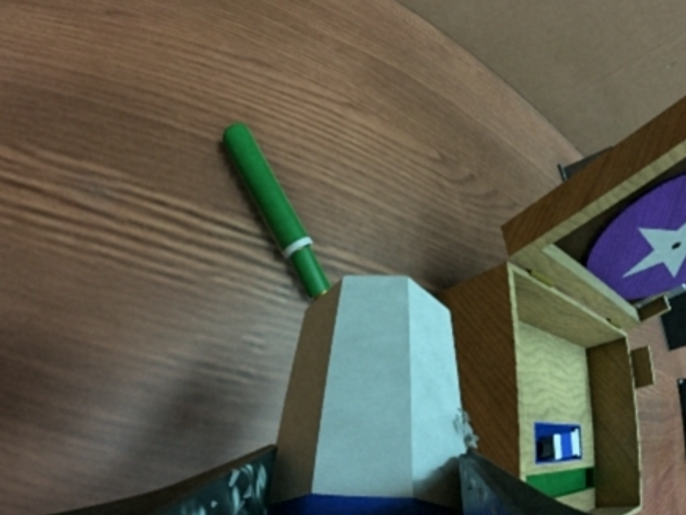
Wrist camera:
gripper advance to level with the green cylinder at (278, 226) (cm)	10.8
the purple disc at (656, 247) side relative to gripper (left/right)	right
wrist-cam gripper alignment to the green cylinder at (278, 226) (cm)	left by 4.7, then up by 4.5
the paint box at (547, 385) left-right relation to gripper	right
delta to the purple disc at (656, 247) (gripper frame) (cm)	right by 17.8, then up by 3.7, then forward by 15.0
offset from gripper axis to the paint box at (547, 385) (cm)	right by 11.6, then down by 6.8
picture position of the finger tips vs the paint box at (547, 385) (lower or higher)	lower
